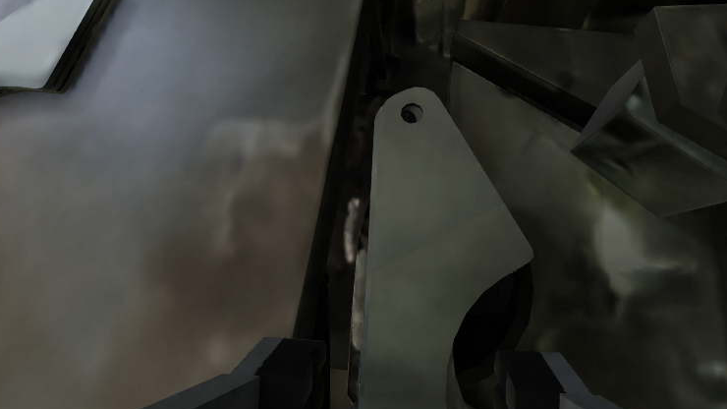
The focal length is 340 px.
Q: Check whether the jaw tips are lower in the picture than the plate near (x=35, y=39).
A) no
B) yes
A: B) yes
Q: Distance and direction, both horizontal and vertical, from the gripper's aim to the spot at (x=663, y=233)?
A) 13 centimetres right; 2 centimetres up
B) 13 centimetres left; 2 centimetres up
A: A) 13 centimetres right; 2 centimetres up
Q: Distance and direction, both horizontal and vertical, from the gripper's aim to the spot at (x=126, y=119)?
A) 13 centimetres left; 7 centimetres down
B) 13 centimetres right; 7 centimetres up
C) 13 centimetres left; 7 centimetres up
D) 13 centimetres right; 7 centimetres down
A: C) 13 centimetres left; 7 centimetres up
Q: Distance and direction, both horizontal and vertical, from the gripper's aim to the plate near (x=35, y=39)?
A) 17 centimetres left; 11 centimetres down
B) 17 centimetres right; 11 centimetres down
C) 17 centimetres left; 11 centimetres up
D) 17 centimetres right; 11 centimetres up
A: C) 17 centimetres left; 11 centimetres up
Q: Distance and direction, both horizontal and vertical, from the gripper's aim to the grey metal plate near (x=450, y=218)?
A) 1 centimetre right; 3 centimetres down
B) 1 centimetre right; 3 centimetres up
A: B) 1 centimetre right; 3 centimetres up
